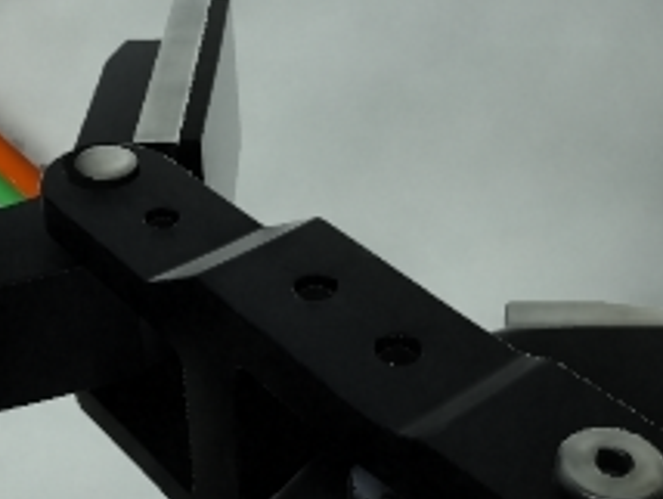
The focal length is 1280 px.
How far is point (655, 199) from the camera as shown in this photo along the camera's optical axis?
0.338 m

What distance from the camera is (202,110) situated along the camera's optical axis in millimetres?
127

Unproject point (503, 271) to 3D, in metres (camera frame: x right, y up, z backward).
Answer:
(0.048, -0.006, -0.359)

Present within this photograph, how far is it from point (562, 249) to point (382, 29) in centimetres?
8.8

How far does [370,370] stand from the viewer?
0.084 m

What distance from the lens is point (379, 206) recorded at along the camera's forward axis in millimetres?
345

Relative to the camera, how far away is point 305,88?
318 millimetres

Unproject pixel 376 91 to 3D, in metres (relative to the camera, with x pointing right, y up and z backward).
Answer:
(0.011, 0.040, -0.318)

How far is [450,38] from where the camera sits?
305 millimetres

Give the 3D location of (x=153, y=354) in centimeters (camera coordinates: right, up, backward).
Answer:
(-1.7, -1.0, -12.1)

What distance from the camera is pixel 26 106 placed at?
327 mm

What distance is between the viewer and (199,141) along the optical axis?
0.123 m

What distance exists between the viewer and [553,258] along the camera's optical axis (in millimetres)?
355

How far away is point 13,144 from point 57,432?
0.397 ft
